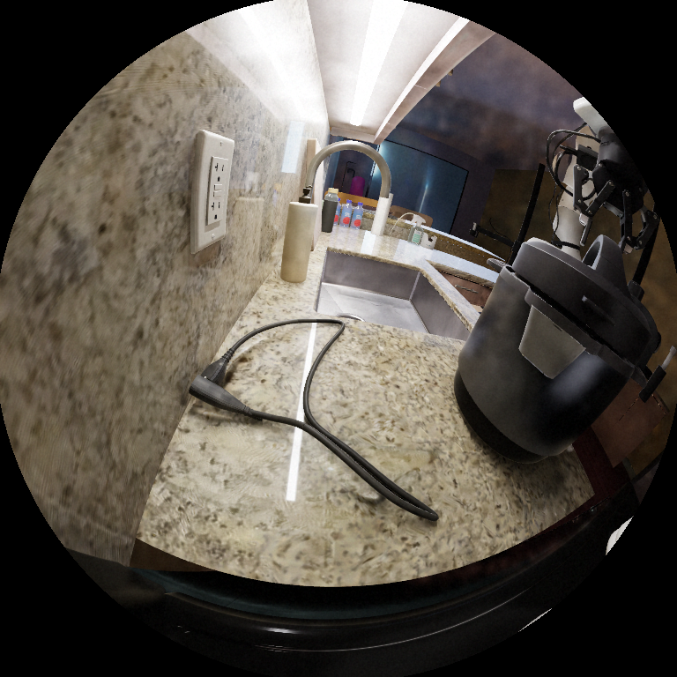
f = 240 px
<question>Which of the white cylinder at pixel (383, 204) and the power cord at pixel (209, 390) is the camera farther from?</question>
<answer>white cylinder</answer>
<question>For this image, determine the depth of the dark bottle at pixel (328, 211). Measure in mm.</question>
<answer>1020</answer>
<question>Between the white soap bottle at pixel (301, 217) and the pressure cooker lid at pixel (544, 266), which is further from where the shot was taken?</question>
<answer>white soap bottle</answer>
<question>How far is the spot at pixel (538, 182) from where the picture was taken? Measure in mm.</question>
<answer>613</answer>
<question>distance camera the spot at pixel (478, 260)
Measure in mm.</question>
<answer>1515</answer>
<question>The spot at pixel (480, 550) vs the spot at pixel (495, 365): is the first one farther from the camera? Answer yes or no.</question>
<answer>No.</answer>
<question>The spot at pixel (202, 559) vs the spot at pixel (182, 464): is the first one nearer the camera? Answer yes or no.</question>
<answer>Yes.</answer>
